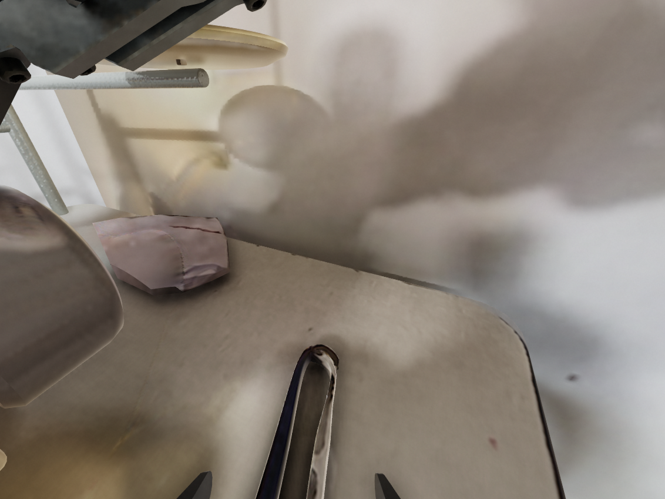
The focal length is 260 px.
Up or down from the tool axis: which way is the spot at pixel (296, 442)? It's down.
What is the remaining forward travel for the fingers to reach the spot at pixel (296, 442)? About 3.1 centimetres, forward only.
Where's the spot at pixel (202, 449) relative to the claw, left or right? For the spot at pixel (202, 449), it's left.
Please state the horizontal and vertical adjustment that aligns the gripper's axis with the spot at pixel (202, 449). Move the gripper 3.5 centimetres to the left and 1.6 centimetres down.
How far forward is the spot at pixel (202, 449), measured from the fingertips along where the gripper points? 2.9 centimetres ahead.
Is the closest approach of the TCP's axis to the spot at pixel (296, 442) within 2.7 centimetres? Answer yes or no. Yes
